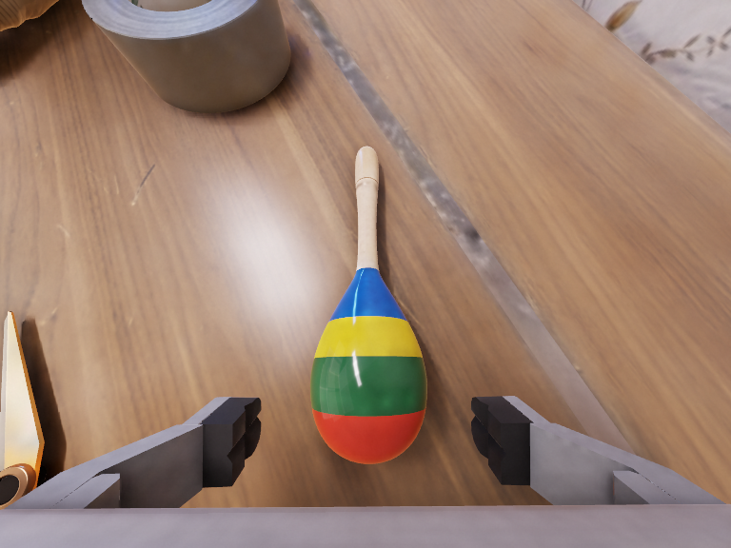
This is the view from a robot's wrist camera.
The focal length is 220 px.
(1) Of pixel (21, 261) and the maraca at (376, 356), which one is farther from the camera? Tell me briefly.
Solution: My answer is pixel (21, 261).
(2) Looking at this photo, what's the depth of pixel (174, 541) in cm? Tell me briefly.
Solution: That's 2.7 cm.
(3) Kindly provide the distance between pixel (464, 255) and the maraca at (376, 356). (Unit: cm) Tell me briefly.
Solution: Straight line: 10.7 cm.
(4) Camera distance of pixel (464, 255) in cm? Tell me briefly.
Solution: It's 15.7 cm away.
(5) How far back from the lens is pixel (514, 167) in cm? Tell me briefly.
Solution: Approximately 17.8 cm.
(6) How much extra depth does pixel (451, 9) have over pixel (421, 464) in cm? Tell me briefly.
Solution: 10.9 cm more distance.
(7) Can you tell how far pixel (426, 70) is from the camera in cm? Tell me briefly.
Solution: Maybe 20.7 cm.
